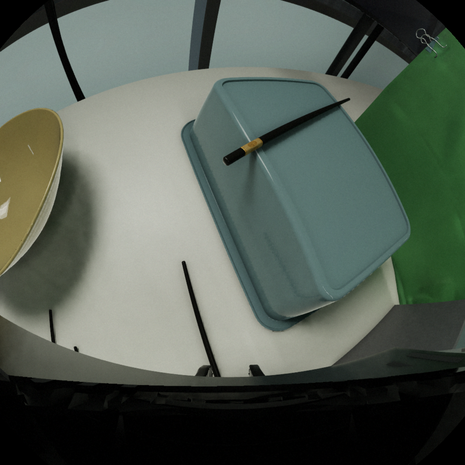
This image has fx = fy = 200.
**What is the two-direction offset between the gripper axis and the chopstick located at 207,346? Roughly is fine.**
left 1 inch; down 1 inch

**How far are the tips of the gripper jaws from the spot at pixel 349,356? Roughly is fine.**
8 inches

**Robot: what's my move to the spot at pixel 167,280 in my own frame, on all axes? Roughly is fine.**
left 3 inches; up 2 inches; forward 3 inches

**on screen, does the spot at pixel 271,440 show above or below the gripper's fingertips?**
below

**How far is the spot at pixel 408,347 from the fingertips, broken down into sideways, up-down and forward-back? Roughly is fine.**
right 8 inches; down 1 inch; forward 1 inch

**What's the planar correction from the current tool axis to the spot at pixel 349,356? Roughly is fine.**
right 6 inches; down 3 inches

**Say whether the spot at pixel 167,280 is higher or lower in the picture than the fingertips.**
higher

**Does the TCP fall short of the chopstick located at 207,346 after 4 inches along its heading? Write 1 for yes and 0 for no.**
0

